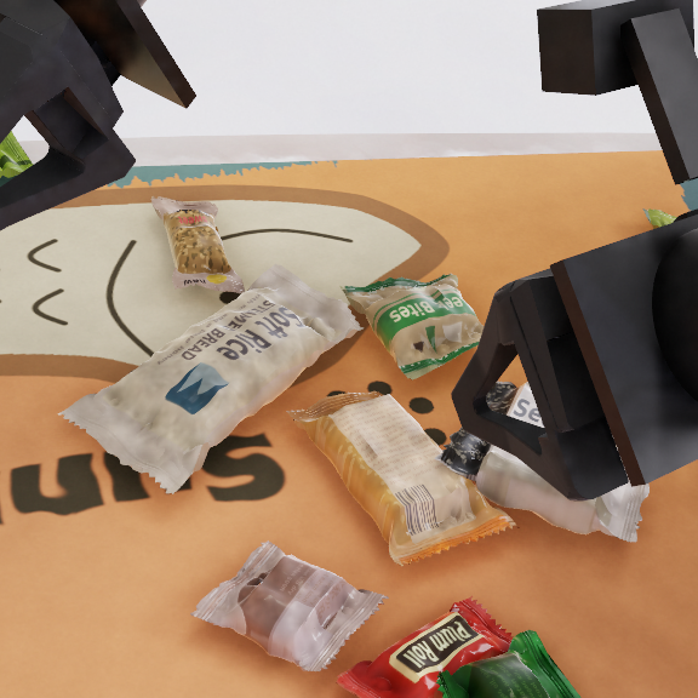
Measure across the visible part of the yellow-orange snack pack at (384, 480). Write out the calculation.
Actual span ≈ 3.7 cm
Edge pixels: (357, 501), (436, 444)
Span in pixels = √((436 - 357)² + (501 - 444)²) = 97 px
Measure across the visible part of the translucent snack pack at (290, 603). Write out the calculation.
Actual span ≈ 3.4 cm
Edge pixels: (267, 652), (309, 563)
Span in pixels = √((309 - 267)² + (652 - 563)²) = 98 px
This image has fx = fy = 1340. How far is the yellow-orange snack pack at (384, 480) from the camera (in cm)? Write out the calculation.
Distance = focal length × actual span / span in pixels = 1340 × 3.7 / 97 = 51.1 cm
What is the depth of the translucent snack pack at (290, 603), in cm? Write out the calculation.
Distance = focal length × actual span / span in pixels = 1340 × 3.4 / 98 = 46.5 cm
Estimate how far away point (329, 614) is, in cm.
45.5
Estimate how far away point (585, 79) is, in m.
0.38
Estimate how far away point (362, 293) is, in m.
0.60
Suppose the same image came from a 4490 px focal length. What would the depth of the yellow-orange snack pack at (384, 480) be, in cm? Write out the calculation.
Distance = focal length × actual span / span in pixels = 4490 × 3.7 / 97 = 171.3 cm
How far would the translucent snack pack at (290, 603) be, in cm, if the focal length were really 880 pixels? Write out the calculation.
Distance = focal length × actual span / span in pixels = 880 × 3.4 / 98 = 30.5 cm
